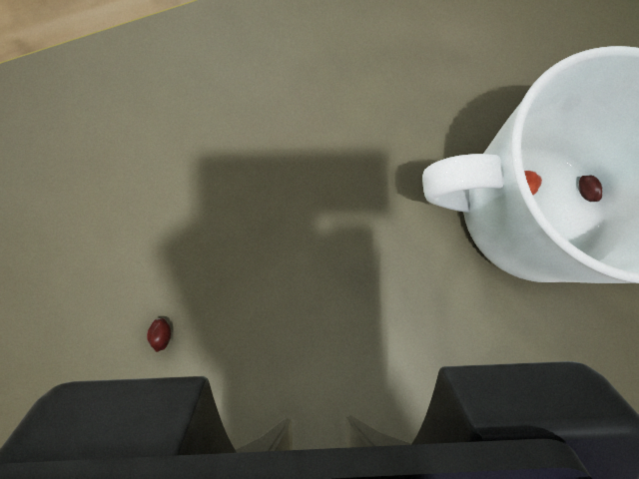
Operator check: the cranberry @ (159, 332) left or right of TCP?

Compared with the jaws, the cranberry @ (159, 332) is off to the left.

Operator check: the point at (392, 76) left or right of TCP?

Compared with the jaws, the point at (392, 76) is off to the right.

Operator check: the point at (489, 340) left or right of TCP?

Compared with the jaws, the point at (489, 340) is off to the right.

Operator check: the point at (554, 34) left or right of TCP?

Compared with the jaws, the point at (554, 34) is off to the right.

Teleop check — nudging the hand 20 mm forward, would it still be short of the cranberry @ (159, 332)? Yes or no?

Yes

